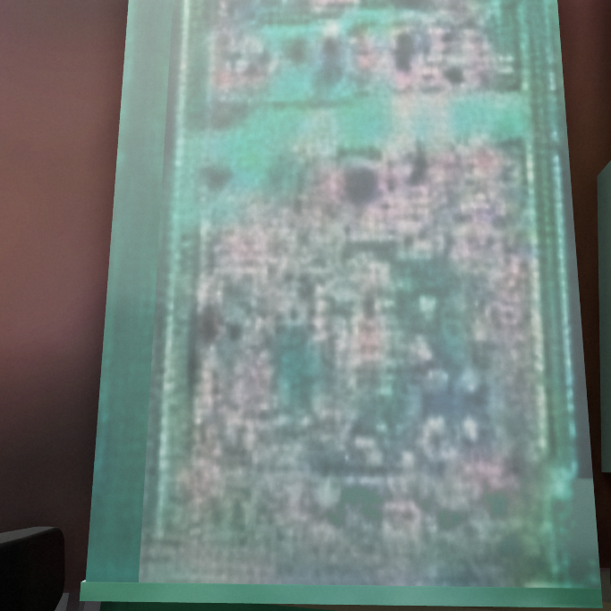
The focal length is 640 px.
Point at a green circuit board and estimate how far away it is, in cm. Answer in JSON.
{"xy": [377, 318], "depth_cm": 9.4}
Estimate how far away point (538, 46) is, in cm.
10.2
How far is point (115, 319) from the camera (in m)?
0.096
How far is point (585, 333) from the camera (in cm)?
11.5
